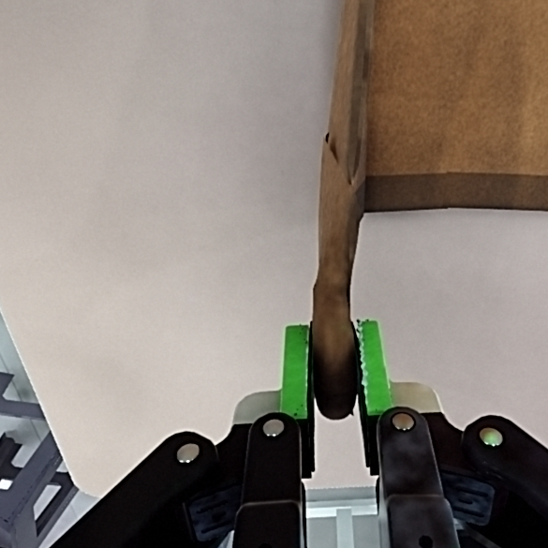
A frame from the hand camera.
Query: Of point [159, 411] and point [478, 512], which sits deeper in the scene?
(1) point [159, 411]
(2) point [478, 512]
Result: (1)
Query: How far apart are point [49, 509] and point [359, 303] in real space, point to point?
(1) 0.72 metres
(2) 1.57 metres
Result: (2)
Query: Could you estimate how far point [49, 509] is from the camera?
(1) 0.42 metres
(2) 0.81 metres
(3) 1.57 metres
Result: (3)
Query: distance camera point [359, 303]
(1) 0.70 metres
(2) 0.37 metres
Result: (2)
Query: dist point [58, 92] to point [214, 505]?
(1) 0.14 metres
(2) 0.62 metres
(3) 0.29 metres
(4) 0.07 metres
Result: (3)
Query: What's the distance from my viewpoint to point [97, 303]?
(1) 0.28 metres
(2) 0.19 metres
(3) 0.39 metres
(4) 0.14 metres
Result: (3)
